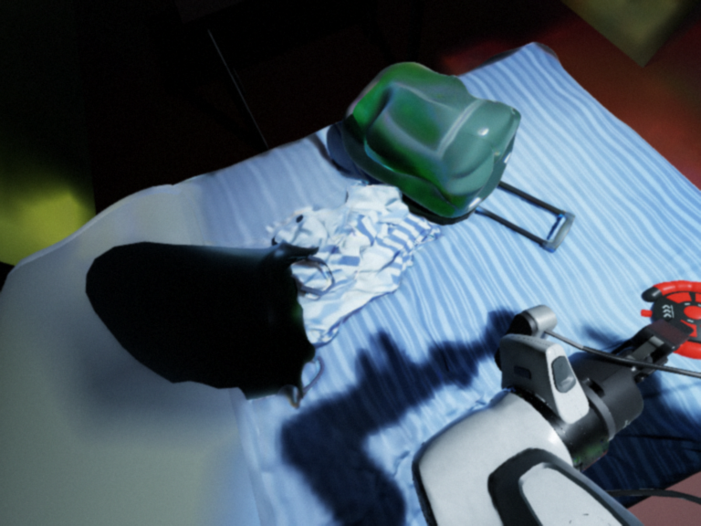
> What distance separates the surface at [481, 345] from the camera?
1. 48.5 cm
2. 102.8 cm
3. 70.6 cm
4. 33.3 cm
3.
> Which is nearer in depth, the surface at [353, 199] or the green trolley bag at [459, 135]?
1. the surface at [353, 199]
2. the green trolley bag at [459, 135]
2.
> How far is the black backpack at [208, 308] from me, looking through this camera?
1. 42.5 cm
2. 91.1 cm
3. 62.2 cm
4. 133.2 cm
3.
> Given the surface at [549, 495] and the surface at [463, 97], return the one farther from the camera.
1. the surface at [463, 97]
2. the surface at [549, 495]
1.
> How far into the scene is the surface at [127, 407], counting from the camera?
1. 250.4 cm
2. 130.6 cm
3. 68.1 cm
4. 480.2 cm
3.
> Out of the surface at [651, 157] and the surface at [663, 440], which is closer in?
1. the surface at [651, 157]
2. the surface at [663, 440]
2.
> Can you measure the green trolley bag at [459, 135] to the surface at [549, 495]?
1. 114.5 cm
2. 63.7 cm
3. 35.4 cm
2.
